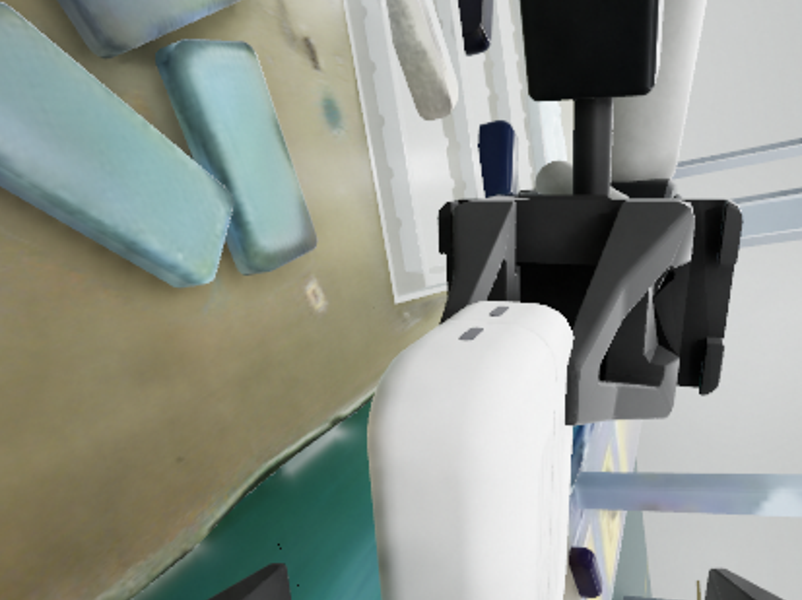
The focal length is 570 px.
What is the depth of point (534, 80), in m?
0.191
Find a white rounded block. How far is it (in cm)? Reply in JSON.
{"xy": [428, 82], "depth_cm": 37.4}
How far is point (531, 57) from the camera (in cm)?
18.6
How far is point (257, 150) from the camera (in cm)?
22.7
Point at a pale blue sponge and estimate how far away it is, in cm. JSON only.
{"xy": [82, 177], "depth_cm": 16.1}
